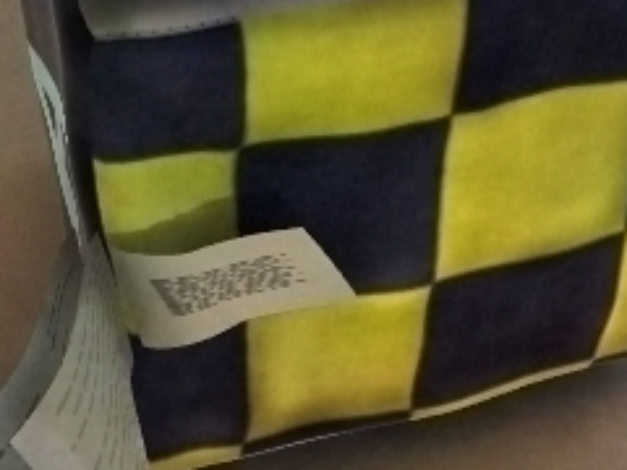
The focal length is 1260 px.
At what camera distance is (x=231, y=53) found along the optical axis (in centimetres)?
12.2

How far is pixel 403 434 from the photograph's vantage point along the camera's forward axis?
0.178 m

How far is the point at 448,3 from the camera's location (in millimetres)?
126

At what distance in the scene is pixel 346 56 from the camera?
4.93 inches

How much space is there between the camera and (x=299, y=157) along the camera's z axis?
0.135 meters

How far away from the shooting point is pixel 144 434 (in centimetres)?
16.2

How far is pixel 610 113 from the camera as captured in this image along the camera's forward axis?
143mm

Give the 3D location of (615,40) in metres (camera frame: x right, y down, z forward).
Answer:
(0.033, -0.022, 0.137)

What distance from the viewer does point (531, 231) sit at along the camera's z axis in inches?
5.96

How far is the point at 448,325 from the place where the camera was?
0.160 metres

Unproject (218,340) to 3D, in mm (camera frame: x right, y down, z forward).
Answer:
(-11, 12, 151)
